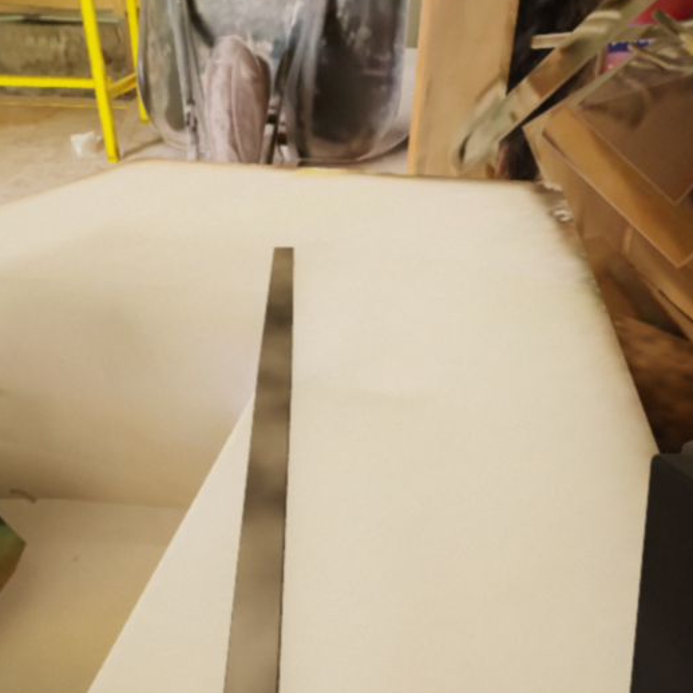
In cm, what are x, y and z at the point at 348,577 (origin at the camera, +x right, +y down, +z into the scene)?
(0.0, 4.0, 12.4)

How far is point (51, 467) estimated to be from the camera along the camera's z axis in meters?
0.23

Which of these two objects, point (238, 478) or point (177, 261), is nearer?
point (238, 478)

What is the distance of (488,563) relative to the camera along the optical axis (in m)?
0.13

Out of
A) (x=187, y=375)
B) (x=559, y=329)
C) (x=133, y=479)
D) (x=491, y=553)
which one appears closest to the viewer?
(x=491, y=553)

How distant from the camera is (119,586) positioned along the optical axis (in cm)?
21.4

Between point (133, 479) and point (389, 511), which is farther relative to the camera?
point (133, 479)

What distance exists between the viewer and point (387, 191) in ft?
0.85

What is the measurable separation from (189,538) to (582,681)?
7.0 cm

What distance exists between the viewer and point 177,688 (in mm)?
107

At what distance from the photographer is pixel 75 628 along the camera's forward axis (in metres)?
0.20

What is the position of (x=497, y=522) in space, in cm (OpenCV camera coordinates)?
(2.8, 3.3, 13.5)

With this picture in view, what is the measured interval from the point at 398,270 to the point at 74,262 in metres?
0.10

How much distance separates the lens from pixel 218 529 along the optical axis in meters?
0.13

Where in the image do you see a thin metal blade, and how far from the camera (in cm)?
[250, 610], 11.4 cm

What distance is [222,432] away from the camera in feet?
0.73

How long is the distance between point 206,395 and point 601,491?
4.66 inches

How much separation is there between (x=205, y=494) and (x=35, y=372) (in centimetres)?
10.4
